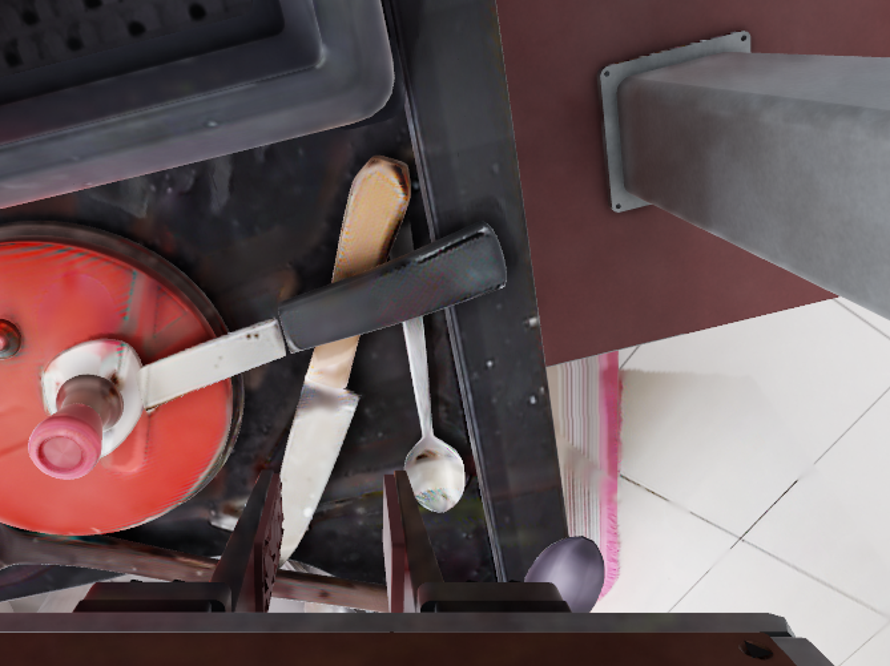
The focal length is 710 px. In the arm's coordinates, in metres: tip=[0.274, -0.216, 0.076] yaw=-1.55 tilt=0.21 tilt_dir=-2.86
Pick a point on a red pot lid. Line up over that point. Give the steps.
Red pot lid: at (120, 340)
Spot straight below the gripper: (325, 337)
Error right in the image ≈ -0.092 m
Error up in the image ≈ -0.001 m
Image right, in the arm's axes = (cos(yaw), sin(yaw)) = (cos(-1.55), sin(-1.55)) = (0.021, -1.000)
Image up, in the arm's axes = (-sin(yaw), cos(yaw)) = (1.000, 0.021)
Move = error right × image right + error up × image up = -0.092 × (0.021, -1.000) + (-0.001) × (1.000, 0.021) = (-0.003, 0.092) m
New position = tip + move = (0.274, -0.216) + (-0.003, 0.092) = (0.271, -0.124) m
Distance to move = √((-0.003)² + 0.092²) = 0.092 m
Lined up already (within 0.02 m)? 0.092 ≥ 0.02, so no
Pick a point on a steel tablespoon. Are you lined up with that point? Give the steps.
Steel tablespoon: at (426, 467)
Spot straight below the gripper: (325, 337)
Error right in the image ≈ 0.055 m
Error up in the image ≈ -0.095 m
Image right, in the arm's axes = (cos(yaw), sin(yaw)) = (cos(-1.55), sin(-1.55)) = (0.021, -1.000)
Image up, in the arm's axes = (-sin(yaw), cos(yaw)) = (1.000, 0.021)
Move = error right × image right + error up × image up = 0.055 × (0.021, -1.000) + (-0.095) × (1.000, 0.021) = (-0.094, -0.057) m
New position = tip + move = (0.274, -0.216) + (-0.094, -0.057) = (0.180, -0.273) m
Distance to move = √((-0.094)² + (-0.057)²) = 0.110 m
Lined up (within 0.02 m)? 0.110 ≥ 0.02, so no
